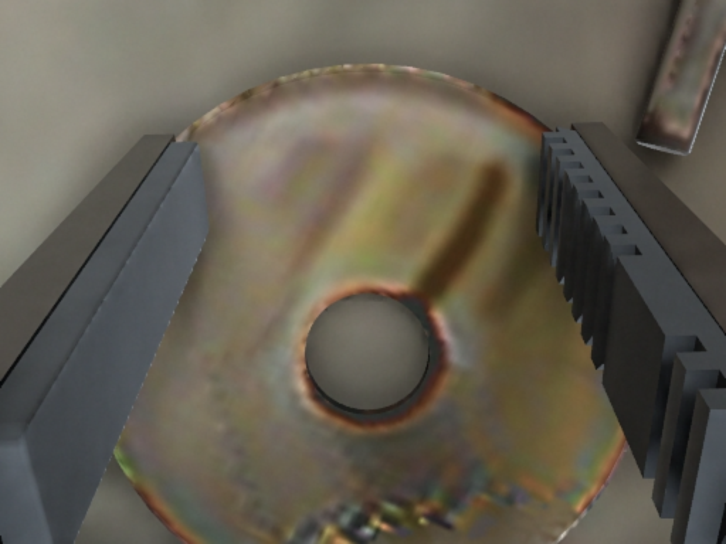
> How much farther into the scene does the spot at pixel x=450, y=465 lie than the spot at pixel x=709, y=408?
About 0.058 meters
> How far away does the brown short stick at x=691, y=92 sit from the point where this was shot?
About 0.093 meters
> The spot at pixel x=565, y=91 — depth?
About 0.100 meters
